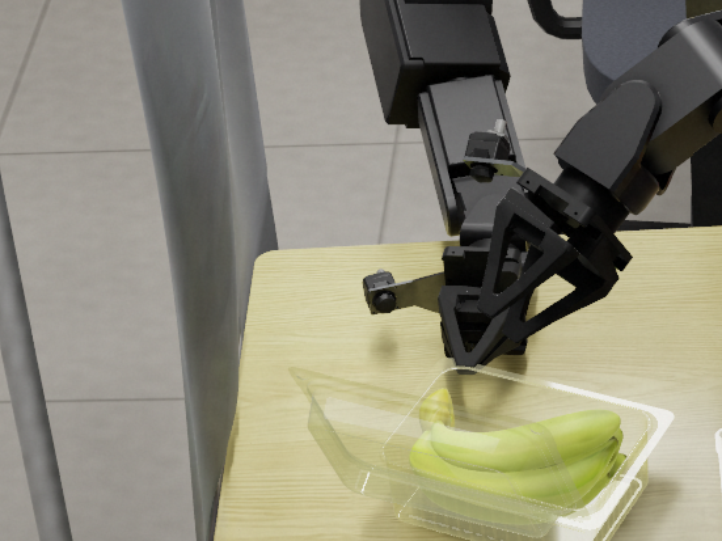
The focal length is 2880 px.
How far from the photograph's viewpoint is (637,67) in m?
2.055

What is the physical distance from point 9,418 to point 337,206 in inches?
23.79

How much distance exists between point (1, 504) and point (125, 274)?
498 mm

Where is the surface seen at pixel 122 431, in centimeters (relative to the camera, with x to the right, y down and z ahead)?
(-30.2, 20.4, 364.1)

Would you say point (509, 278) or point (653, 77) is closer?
point (653, 77)

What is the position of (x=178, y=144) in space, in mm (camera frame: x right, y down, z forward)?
(-129, -89, 2044)

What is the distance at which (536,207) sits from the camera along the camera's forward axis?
6.635 feet

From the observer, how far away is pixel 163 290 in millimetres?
3893

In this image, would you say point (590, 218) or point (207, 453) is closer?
point (590, 218)

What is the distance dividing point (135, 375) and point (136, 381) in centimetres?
1.5

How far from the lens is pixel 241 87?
2580 mm

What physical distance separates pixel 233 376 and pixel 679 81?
1.589 ft

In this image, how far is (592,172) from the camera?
6.658 feet

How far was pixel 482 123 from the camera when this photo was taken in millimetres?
2549

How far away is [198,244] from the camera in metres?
2.124

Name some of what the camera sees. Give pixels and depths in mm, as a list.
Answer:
- clear plastic clamshell container (429, 446): 2060 mm

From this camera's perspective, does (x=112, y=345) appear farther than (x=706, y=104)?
Yes

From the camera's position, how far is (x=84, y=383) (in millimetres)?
3735
